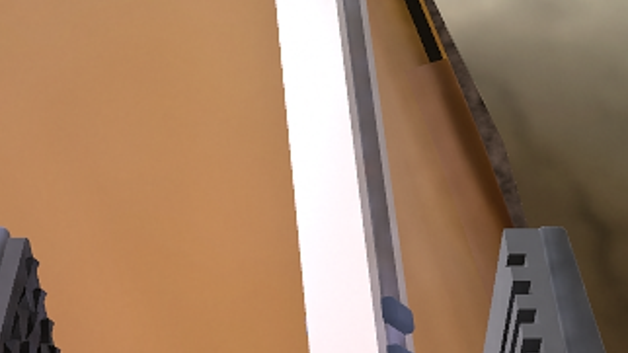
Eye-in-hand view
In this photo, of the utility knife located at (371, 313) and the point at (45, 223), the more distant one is the point at (45, 223).
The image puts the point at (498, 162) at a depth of 190 mm.
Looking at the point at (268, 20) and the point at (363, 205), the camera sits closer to the point at (363, 205).
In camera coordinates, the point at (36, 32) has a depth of 196 mm.
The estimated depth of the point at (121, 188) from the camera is 185 mm.
